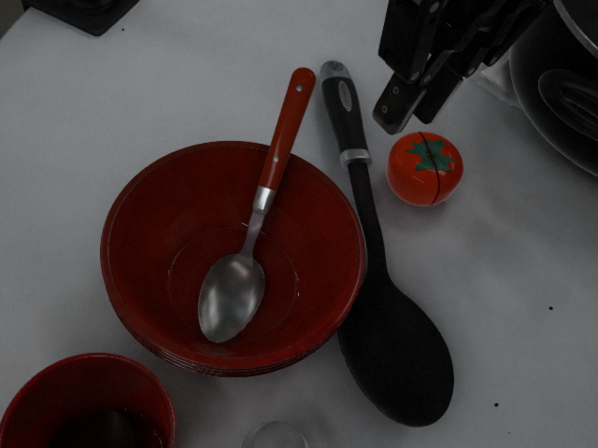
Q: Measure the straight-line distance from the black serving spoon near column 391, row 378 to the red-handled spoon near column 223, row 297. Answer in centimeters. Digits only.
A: 12.4
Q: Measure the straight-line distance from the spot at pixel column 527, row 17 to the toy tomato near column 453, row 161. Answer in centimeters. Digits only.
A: 13.9
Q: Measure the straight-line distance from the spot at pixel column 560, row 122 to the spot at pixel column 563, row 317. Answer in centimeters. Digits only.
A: 15.2
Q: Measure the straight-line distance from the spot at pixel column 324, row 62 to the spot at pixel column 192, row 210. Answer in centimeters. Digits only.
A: 22.2
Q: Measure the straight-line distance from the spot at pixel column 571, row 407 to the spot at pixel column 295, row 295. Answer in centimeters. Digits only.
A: 20.3
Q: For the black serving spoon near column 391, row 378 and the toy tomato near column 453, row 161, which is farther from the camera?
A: toy tomato
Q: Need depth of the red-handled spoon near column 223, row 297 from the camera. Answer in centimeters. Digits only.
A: 44.4
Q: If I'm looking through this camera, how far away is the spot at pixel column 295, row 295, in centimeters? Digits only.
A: 45.3
